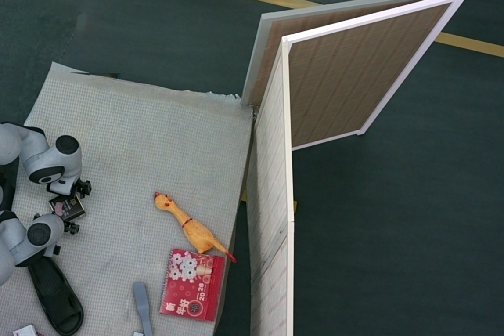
The estimated width of the red calendar is 0.6 feet.
Of the folding screen and the yellow rubber chicken, the one nearer the lens is the folding screen.
